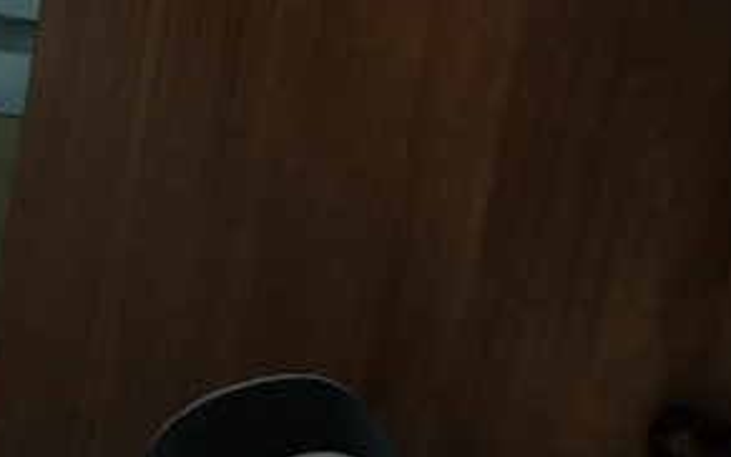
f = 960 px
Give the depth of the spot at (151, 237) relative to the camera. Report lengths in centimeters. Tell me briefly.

The estimated depth of the spot at (151, 237) from the camera is 22.7 centimeters.

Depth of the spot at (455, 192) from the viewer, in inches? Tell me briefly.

From the viewpoint of this photo, the spot at (455, 192) is 9.3 inches away.

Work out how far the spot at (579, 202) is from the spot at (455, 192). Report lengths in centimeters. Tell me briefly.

The Euclidean distance from the spot at (579, 202) to the spot at (455, 192) measures 3.0 centimeters.

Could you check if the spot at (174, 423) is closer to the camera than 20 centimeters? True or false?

true

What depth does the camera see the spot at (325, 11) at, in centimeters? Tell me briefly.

The depth of the spot at (325, 11) is 23.0 centimeters.

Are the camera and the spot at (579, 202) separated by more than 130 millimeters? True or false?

true

